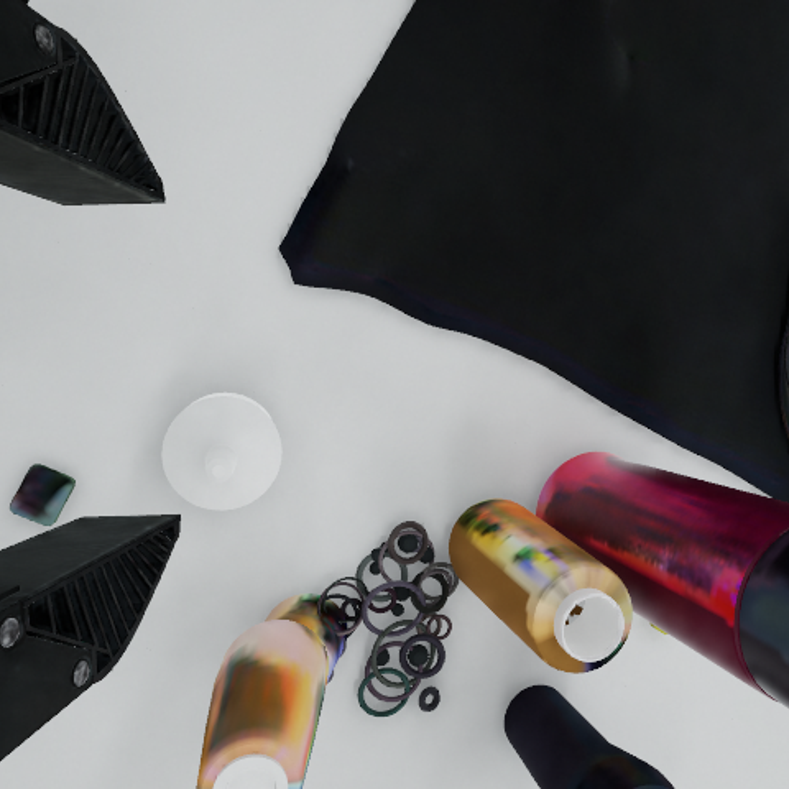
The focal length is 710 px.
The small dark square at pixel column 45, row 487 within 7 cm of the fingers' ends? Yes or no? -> No
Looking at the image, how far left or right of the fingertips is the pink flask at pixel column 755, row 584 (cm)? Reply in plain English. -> The horizontal offset in the image from the tool tip to the pink flask at pixel column 755, row 584 is 17.6 cm to the right.
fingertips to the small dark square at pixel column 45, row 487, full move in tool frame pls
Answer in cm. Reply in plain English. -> The hand-frame displacement from the fingertips to the small dark square at pixel column 45, row 487 is 10.7 cm to the left, 5.3 cm down and 11.4 cm forward.
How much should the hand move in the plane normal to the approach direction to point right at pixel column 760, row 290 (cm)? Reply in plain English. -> In the end effector's frame, pointing the fingers straight at pixel column 760, row 290 calls for a shift of 24.7 cm to the right and 4.3 cm up.
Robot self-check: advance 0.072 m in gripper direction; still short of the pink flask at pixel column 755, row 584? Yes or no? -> No
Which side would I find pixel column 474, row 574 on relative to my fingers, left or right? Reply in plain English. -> To center on pixel column 474, row 574, the arm must translate right.
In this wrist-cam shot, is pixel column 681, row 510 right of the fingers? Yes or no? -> Yes
